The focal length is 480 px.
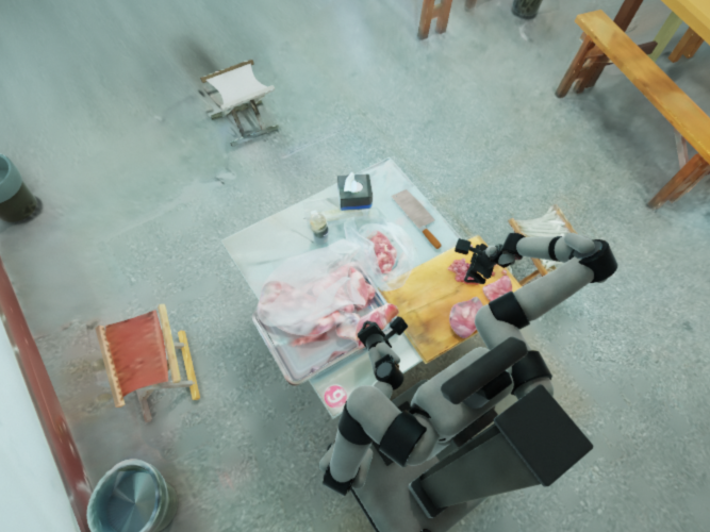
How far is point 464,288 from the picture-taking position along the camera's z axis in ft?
5.737

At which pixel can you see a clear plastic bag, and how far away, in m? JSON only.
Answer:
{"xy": [309, 281], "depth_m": 1.651}

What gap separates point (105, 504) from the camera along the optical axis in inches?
64.05

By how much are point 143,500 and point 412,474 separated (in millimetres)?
932

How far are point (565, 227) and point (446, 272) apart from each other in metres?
0.728

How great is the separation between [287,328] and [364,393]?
70.1 centimetres

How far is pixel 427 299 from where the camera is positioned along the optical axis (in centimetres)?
172.3

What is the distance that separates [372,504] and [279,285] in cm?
82.4

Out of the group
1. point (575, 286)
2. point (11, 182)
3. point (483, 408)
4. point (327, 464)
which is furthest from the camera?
point (11, 182)

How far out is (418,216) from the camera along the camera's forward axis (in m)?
1.922

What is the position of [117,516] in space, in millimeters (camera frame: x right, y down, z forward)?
(-798, 844, 1620)

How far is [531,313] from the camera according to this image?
1.052m

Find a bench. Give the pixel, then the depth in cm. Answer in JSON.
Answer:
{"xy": [696, 130], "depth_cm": 223.9}

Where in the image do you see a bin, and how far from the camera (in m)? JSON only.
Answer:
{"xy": [139, 502], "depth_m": 1.642}

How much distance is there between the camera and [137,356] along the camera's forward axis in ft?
5.873

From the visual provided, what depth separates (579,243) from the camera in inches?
41.71

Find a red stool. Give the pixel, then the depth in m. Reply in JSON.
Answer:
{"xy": [128, 342], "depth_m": 1.811}

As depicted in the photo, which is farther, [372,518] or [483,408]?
[372,518]

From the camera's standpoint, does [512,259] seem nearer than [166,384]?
Yes

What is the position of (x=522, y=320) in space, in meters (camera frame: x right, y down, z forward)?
(0.374, 0.123, 1.057)

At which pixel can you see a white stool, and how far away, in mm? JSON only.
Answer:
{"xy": [233, 83], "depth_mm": 2516}

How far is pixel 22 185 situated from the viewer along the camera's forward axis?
2.303m
